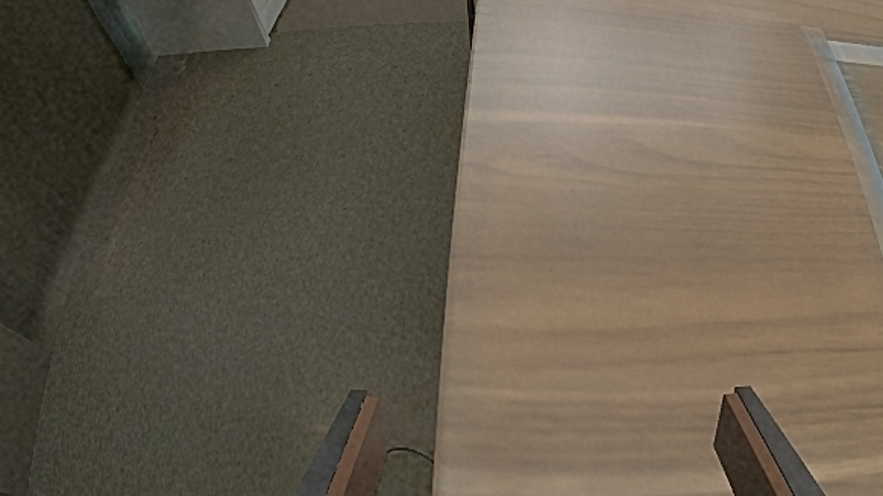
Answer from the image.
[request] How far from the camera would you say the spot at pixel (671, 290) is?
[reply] 24.5 cm
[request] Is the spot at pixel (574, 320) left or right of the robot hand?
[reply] Right
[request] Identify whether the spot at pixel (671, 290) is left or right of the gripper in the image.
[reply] Right
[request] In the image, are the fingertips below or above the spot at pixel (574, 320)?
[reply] Below
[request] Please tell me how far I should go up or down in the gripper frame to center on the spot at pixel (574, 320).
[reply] Down by 3.0 cm
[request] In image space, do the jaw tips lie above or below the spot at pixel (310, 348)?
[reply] Below
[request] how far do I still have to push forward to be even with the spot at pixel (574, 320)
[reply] 11.2 cm
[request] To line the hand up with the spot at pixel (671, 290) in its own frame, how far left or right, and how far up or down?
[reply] Right by 5.7 cm and down by 2.1 cm
